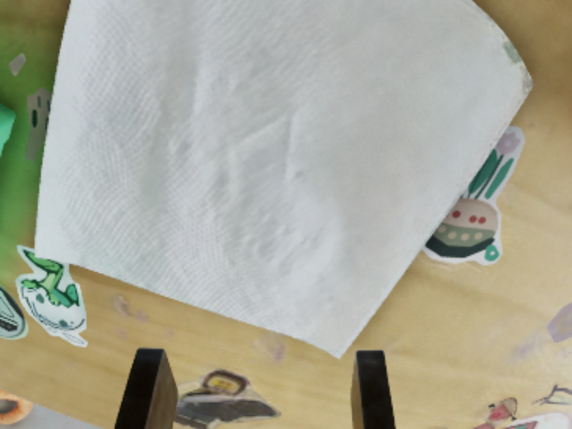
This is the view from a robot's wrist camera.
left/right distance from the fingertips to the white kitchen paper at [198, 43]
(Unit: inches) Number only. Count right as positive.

-0.8

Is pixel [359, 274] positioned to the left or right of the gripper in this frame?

right

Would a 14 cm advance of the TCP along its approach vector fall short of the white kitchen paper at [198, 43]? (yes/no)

no

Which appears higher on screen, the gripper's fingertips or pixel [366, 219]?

pixel [366, 219]

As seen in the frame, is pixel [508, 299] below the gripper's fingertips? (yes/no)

no

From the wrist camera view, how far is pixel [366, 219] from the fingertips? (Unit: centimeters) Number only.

6.9

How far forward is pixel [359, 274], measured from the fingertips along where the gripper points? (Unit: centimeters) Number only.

5.8

